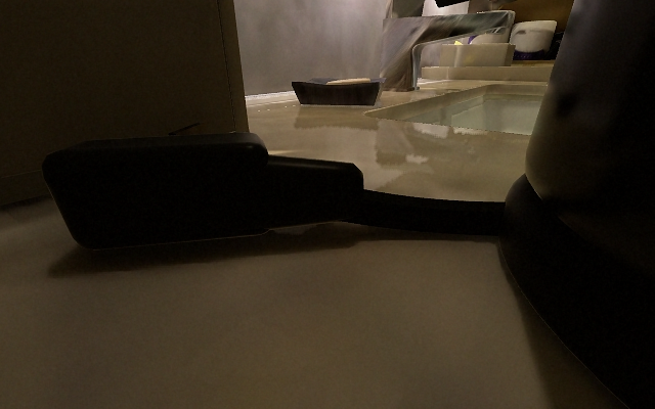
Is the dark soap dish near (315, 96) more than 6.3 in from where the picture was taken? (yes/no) yes
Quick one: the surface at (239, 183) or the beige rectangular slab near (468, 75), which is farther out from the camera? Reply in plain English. In terms of distance to the camera, between the beige rectangular slab near (468, 75) and the surface at (239, 183) the larger belongs to the beige rectangular slab near (468, 75).
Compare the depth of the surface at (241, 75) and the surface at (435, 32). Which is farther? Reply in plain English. Between the surface at (241, 75) and the surface at (435, 32), the one lying at greater depth is the surface at (435, 32).
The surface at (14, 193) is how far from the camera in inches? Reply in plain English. Seen from the camera, the surface at (14, 193) lies at a depth of 3.7 in.
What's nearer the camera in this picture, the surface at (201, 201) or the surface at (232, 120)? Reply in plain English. Of the surface at (201, 201) and the surface at (232, 120), the camera is closer to the surface at (201, 201).
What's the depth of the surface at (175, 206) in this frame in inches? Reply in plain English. From the lens, the surface at (175, 206) is about 2.6 in away.
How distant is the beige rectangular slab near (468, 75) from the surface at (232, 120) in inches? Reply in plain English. The distance from the surface at (232, 120) to the beige rectangular slab near (468, 75) is 27.9 in.
